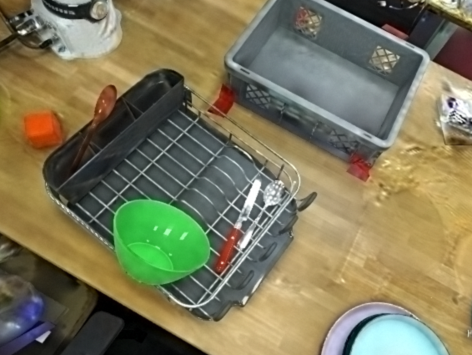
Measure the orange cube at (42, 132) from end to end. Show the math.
Physical size ≈ 7.0 cm
Endpoints: (39, 111), (45, 146)
Apparent size = √((45 - 39)² + (146 - 111)²) = 36 px
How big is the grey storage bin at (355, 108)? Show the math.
Physical size ≈ 39.2 cm
Endpoints: (241, 34), (405, 116)
Apparent size = √((405 - 241)² + (116 - 34)²) = 183 px
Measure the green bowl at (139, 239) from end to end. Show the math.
Physical size ≈ 15.5 cm
Endpoints: (114, 242), (209, 242)
Apparent size = 209 - 114 = 95 px
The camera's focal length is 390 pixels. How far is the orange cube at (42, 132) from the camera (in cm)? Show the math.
Depth = focal length · physical size / apparent size = 390 · 7.0 / 36 = 75.8 cm
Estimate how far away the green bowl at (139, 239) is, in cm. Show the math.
Depth = focal length · physical size / apparent size = 390 · 15.5 / 95 = 63.6 cm
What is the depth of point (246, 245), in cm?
73.1
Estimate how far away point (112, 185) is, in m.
0.759
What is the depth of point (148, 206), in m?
0.661
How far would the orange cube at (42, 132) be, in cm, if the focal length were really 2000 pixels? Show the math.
Depth = focal length · physical size / apparent size = 2000 · 7.0 / 36 = 388.9 cm
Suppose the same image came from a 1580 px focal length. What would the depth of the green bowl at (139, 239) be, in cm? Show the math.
Depth = focal length · physical size / apparent size = 1580 · 15.5 / 95 = 257.8 cm
